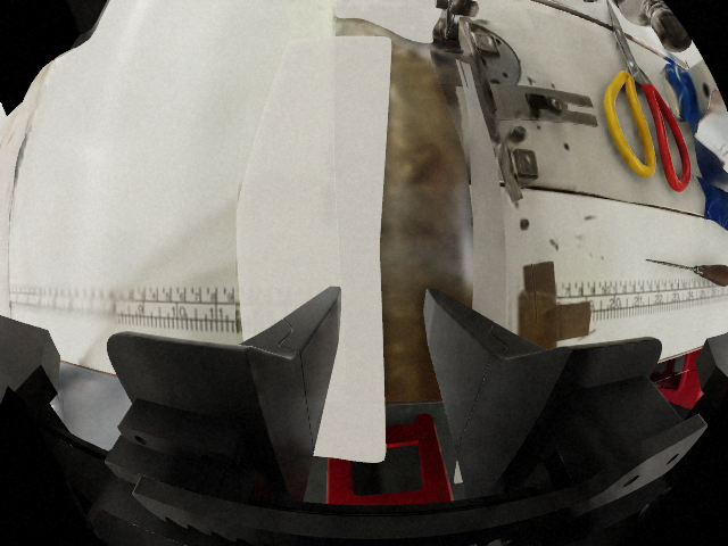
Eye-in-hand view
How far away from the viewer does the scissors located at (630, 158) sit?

141 mm

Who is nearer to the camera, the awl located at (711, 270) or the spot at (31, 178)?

The awl located at (711, 270)

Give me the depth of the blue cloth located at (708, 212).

145 mm

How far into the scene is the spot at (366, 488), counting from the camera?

892 mm

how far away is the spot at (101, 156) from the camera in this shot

151 mm

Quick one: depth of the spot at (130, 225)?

149 mm

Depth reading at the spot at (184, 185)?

150 mm

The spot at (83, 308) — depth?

147 mm

